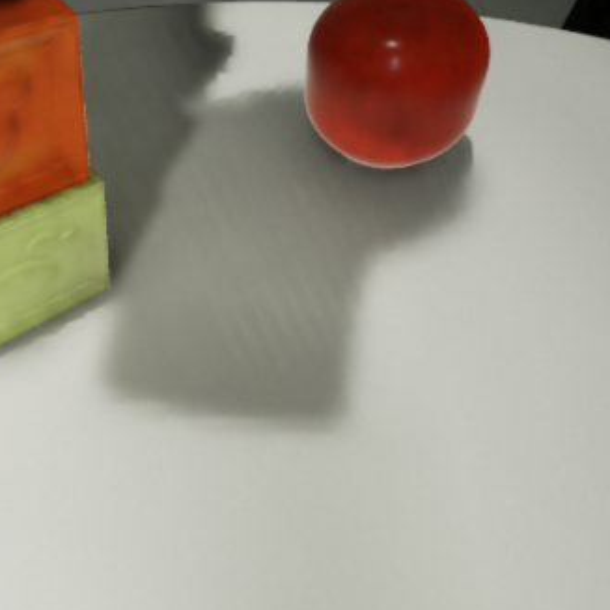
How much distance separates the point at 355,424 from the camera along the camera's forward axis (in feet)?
0.678

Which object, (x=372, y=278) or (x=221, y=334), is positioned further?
(x=372, y=278)

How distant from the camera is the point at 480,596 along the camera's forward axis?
0.187 metres

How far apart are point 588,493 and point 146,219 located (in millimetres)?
172

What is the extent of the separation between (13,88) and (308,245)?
135 millimetres

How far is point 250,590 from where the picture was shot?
0.570 ft

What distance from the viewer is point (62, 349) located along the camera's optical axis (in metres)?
0.198

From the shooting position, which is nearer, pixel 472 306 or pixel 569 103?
pixel 472 306

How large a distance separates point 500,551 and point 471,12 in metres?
0.183

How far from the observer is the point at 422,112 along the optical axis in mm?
231

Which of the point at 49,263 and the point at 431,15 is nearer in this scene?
the point at 49,263

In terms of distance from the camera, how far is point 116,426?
0.618 feet

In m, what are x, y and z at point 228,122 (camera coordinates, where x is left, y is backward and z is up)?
(0.036, -0.279, 0.087)

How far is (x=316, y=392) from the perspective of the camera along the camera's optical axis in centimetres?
21.0

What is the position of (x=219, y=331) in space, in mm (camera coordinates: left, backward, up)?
(30, -215, -8)

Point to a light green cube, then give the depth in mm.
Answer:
(55, 267), 187 mm

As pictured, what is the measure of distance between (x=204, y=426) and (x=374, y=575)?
2.38 inches

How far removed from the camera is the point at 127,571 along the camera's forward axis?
16.9 cm
